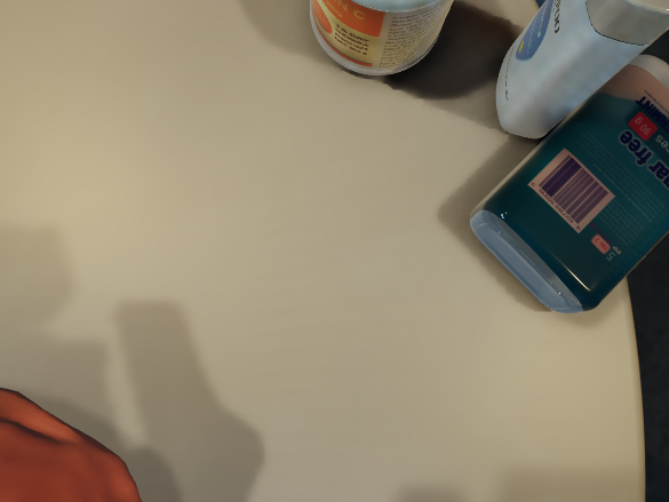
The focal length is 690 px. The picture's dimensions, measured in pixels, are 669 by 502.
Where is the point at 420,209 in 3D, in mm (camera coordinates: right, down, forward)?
(36, -17, 289)

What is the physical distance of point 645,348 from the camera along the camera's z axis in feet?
4.479

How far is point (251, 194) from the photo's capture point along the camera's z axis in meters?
0.287

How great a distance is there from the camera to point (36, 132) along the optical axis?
28.6cm

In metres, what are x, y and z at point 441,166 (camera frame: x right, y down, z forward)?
(0.045, -0.036, 0.291)

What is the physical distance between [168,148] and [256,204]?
4.3 cm

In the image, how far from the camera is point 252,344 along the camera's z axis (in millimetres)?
280

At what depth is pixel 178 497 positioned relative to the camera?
0.273m

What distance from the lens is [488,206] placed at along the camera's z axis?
0.256 metres

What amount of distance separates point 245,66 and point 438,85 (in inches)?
3.24

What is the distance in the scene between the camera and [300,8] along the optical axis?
29.6 centimetres

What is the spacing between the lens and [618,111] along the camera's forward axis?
256mm

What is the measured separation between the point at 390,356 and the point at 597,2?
152mm

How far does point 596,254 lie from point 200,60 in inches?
6.94
